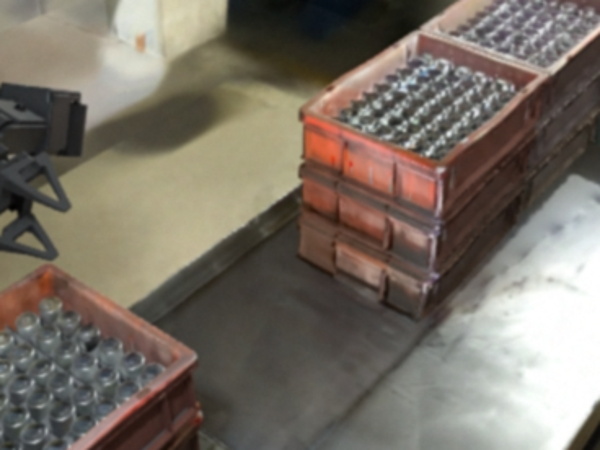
In this picture, how far from the camera is the red crate @ [339, 147]? It's roughly 1.6 m from the lens.
Which has more distance from the camera: the surface at [2, 132] or the surface at [532, 92]? Looks like the surface at [532, 92].
is the camera less than 0.8 m away from the surface at [388, 59]
(Y/N) N.
Could you tell me how far apart the red crate @ [339, 147] and the surface at [388, 59] really are? Roughly 0.3 m.
